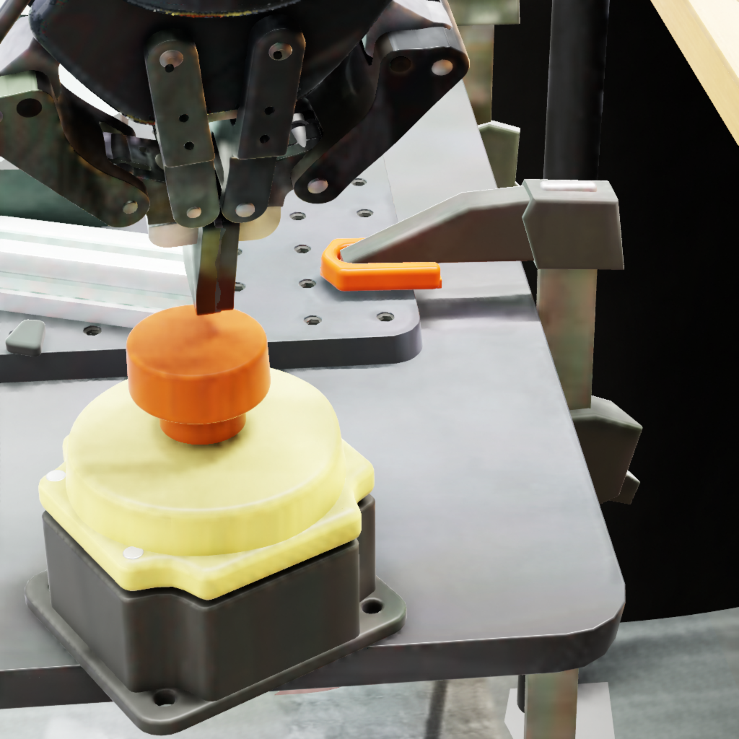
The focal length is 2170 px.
depth of the stop button box seen at (226,452): 596 mm.
estimated depth of the spot at pixel (458,382): 743 mm.
the spot at pixel (576,547) camera range: 665 mm.
depth separation the spot at pixel (353,337) to the spot at pixel (727,290): 1030 mm.
